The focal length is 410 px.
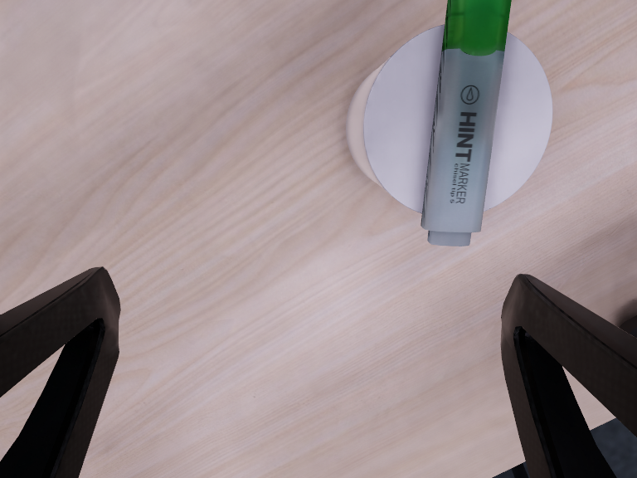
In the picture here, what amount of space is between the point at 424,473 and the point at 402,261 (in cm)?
19.1

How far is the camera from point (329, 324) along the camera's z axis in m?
0.31

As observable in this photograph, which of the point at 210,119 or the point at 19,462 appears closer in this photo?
the point at 19,462

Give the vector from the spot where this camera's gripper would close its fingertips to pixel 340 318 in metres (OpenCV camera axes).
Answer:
(0.019, 0.047, 0.209)

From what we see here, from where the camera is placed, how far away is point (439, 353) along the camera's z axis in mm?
316

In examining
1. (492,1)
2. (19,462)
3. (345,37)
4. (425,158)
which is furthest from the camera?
(345,37)

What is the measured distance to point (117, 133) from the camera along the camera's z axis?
272 mm

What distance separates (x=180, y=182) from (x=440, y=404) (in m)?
0.26

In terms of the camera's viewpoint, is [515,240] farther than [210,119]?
Yes

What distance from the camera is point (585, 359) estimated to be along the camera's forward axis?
0.229 ft

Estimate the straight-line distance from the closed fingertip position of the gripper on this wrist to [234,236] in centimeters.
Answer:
20.2

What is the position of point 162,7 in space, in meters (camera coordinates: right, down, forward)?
(-0.097, -0.143, 0.253)

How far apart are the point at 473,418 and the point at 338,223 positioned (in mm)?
197

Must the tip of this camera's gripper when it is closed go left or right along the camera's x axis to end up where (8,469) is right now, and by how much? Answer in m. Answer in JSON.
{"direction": "left", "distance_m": 0.057}

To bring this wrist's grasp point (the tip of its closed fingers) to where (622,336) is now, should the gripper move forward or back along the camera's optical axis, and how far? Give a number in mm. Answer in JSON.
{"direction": "back", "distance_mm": 28}

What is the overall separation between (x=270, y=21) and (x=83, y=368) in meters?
0.23

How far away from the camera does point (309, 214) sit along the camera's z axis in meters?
0.29

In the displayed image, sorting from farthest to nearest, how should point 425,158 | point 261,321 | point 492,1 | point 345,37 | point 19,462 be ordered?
point 261,321
point 345,37
point 425,158
point 492,1
point 19,462

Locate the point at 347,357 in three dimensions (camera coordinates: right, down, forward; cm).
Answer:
(2.3, 9.2, 31.7)

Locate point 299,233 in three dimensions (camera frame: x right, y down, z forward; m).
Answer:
(-0.013, -0.004, 0.291)

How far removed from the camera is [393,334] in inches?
12.28

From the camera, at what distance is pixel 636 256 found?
0.972 feet

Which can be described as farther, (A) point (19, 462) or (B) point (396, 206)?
(B) point (396, 206)

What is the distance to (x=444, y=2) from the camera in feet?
0.83

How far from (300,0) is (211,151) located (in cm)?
11.0

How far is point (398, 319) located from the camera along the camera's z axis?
0.31 meters

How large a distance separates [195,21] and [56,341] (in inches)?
9.34
